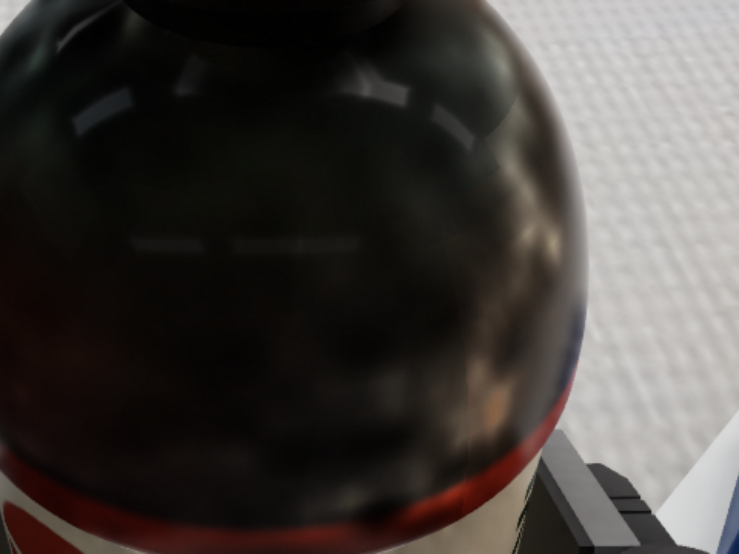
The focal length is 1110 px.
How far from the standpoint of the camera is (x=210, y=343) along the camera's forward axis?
83 mm

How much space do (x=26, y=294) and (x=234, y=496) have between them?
23 millimetres

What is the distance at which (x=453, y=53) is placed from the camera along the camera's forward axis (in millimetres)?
91

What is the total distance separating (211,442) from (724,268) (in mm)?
317

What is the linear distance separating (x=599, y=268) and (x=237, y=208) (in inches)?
11.88

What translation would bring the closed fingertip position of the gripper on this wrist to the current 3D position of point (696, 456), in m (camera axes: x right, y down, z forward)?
(0.106, 0.020, 0.164)

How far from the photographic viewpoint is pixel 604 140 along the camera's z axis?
42.3 centimetres

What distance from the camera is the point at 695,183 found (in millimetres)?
407

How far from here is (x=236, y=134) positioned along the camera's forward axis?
8.2 centimetres

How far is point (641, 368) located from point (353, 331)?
10.61 inches

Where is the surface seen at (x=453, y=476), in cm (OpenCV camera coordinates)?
(0.7, 1.7, 9.5)

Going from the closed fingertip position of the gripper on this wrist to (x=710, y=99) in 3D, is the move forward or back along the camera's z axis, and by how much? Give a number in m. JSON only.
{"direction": "forward", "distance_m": 0.296}

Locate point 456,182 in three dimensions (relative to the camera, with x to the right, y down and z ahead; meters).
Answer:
(0.007, -0.007, 0.087)

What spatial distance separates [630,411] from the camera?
326mm

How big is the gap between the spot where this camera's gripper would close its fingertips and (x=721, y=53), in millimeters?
381

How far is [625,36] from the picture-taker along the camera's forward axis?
0.480m

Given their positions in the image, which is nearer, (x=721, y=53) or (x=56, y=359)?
(x=56, y=359)

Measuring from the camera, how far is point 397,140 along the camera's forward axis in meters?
0.085

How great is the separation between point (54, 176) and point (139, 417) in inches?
0.78

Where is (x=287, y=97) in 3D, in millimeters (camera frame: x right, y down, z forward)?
(-6, -13, 83)

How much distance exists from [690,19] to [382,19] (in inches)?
17.26

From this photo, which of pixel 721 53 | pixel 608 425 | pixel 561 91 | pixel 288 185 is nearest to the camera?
pixel 288 185

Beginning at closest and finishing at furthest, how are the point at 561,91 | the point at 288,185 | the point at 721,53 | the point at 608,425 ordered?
the point at 288,185
the point at 608,425
the point at 561,91
the point at 721,53

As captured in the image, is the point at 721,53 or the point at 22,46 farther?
the point at 721,53

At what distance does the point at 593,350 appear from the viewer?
1.126 ft

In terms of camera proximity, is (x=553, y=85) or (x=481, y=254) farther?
(x=553, y=85)
